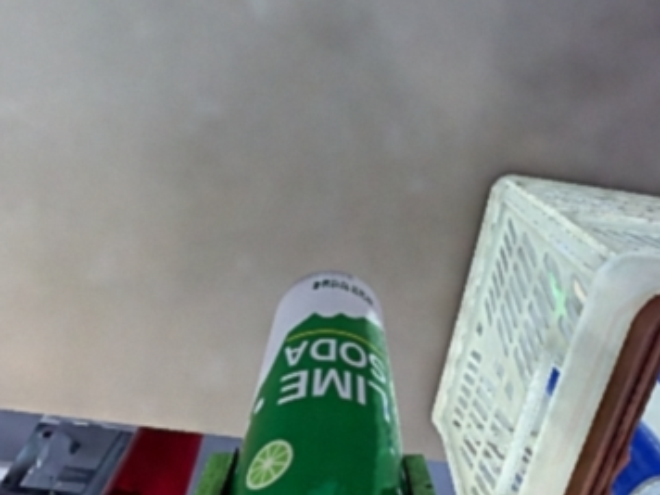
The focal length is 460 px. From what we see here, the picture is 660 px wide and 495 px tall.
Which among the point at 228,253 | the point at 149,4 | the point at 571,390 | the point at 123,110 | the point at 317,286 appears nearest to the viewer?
the point at 317,286

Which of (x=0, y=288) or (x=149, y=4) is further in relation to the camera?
(x=0, y=288)

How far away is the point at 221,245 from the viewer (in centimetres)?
39.6

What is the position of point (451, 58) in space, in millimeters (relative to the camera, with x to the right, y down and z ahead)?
(92, -144, 331)

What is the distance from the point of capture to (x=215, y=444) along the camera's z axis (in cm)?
164.5

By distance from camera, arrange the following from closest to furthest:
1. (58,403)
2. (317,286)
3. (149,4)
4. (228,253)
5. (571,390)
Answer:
(317,286)
(571,390)
(149,4)
(228,253)
(58,403)

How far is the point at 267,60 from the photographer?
33.5 centimetres

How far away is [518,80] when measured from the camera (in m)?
0.336

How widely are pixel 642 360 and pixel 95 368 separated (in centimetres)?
43.7

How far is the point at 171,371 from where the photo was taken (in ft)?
1.469

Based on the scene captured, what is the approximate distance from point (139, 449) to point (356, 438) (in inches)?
47.55

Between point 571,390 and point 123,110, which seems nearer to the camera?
point 571,390

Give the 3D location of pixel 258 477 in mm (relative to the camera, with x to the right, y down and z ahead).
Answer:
(-18, 58, 124)

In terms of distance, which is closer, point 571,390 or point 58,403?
point 571,390

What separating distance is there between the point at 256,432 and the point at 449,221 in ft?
0.921

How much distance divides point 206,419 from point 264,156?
26.9 cm

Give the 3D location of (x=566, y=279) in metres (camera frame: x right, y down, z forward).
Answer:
(0.134, 0.016, 0.259)

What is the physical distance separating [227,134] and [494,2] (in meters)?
0.224

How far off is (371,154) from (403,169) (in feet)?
0.094

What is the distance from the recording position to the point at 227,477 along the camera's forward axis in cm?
13.8

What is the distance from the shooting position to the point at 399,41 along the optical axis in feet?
1.073

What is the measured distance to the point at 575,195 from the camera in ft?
1.160

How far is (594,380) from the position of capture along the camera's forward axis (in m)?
0.214
